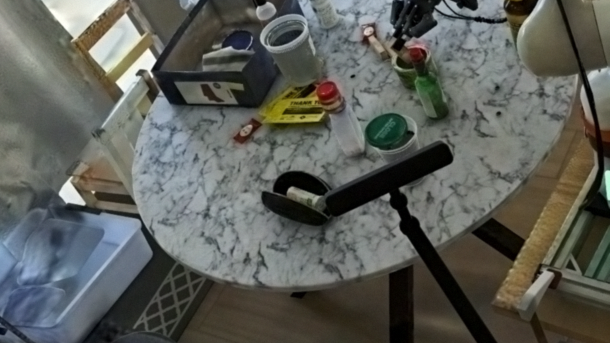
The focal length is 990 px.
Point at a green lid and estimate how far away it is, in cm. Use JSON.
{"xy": [389, 123], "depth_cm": 192.7}
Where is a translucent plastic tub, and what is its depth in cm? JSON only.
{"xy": [297, 53], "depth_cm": 223.6}
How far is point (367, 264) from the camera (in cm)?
184.7
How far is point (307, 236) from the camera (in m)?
1.96
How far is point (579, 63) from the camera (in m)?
1.47
